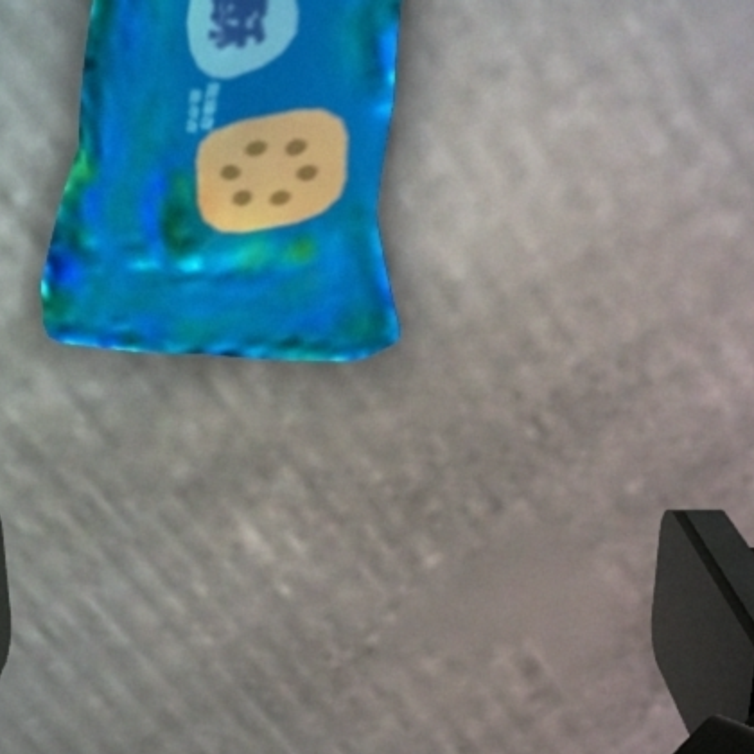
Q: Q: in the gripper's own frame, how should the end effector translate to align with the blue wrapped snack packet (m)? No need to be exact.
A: Left by 0.01 m and up by 0.04 m.
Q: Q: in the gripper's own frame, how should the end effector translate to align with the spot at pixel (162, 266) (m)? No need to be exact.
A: Left by 0.03 m and up by 0.02 m.
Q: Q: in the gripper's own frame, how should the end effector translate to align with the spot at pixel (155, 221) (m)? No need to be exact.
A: Left by 0.03 m and up by 0.03 m.
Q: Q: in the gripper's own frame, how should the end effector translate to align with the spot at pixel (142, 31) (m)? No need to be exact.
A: Left by 0.04 m and up by 0.06 m.
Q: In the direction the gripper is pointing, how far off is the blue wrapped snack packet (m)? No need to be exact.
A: Approx. 0.09 m.
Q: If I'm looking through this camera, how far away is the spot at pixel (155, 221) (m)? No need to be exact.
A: Approx. 0.25 m.
